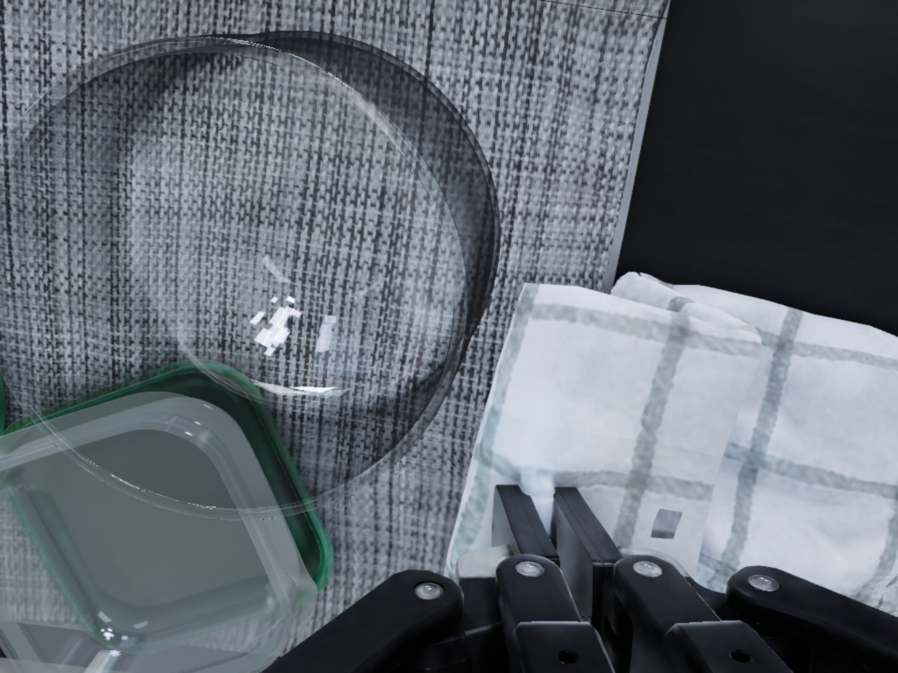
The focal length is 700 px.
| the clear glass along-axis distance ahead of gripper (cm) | 5.0 |
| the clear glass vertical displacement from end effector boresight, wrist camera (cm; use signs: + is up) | +6.7 |
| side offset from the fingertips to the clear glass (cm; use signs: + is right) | -7.1 |
